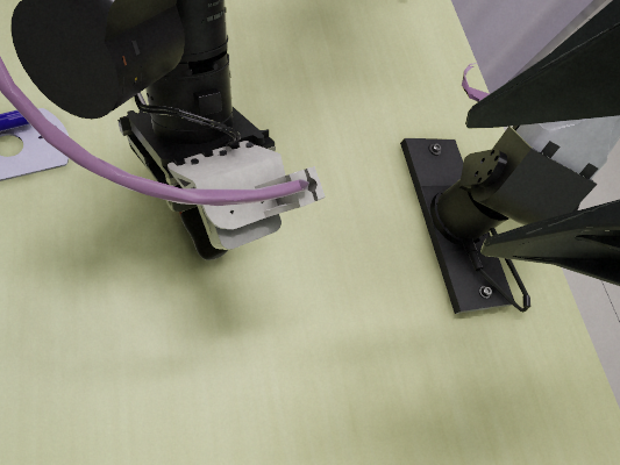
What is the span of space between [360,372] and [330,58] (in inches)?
14.81

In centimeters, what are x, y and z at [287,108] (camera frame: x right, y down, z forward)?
(-2.5, -13.9, 52.1)

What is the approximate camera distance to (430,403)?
43.7cm

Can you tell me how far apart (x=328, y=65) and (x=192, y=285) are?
1.071ft

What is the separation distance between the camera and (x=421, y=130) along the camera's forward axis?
58.1 cm

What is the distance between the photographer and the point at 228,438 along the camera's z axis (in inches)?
14.35

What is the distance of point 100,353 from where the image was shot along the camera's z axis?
35.7 cm

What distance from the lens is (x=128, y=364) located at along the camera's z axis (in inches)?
14.21

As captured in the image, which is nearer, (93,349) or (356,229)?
(93,349)

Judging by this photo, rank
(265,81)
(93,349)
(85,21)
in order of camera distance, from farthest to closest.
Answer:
(265,81)
(93,349)
(85,21)

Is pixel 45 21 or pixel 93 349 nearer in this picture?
pixel 45 21

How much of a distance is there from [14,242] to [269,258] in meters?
0.21

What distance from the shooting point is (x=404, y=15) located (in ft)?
2.18

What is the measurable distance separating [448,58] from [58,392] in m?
0.61

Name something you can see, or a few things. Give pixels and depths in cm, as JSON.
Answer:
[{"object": "white mounting plate", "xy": [34, 158], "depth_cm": 39.6}]

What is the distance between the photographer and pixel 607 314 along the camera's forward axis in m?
1.61

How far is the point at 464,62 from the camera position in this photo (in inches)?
26.30

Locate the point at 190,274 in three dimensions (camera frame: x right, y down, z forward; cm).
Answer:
(-10.5, 3.7, 40.6)
